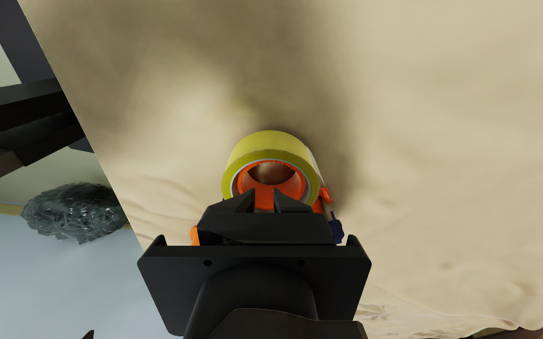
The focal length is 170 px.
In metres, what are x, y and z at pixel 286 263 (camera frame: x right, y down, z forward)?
(0.007, 0.041, 0.075)

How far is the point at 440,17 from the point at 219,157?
0.226m

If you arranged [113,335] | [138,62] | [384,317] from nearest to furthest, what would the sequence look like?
1. [138,62]
2. [384,317]
3. [113,335]

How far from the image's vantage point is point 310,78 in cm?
15.6

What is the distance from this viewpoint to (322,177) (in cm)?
22.4

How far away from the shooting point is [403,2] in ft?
0.412

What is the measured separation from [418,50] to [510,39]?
0.225ft

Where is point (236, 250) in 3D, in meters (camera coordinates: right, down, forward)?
(-0.015, 0.036, 0.076)

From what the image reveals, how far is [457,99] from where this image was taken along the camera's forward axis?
0.166m

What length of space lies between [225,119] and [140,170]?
133 millimetres

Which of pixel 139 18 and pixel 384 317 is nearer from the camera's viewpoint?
pixel 139 18

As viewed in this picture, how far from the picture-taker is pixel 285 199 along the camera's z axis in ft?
0.402

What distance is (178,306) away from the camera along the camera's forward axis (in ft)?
0.289

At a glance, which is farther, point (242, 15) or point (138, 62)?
point (138, 62)

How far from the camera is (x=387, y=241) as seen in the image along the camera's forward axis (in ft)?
0.973

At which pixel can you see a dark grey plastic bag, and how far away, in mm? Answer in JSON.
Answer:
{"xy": [53, 206], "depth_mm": 1073}

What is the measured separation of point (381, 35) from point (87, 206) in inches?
64.54

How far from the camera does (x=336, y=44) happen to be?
0.463 feet
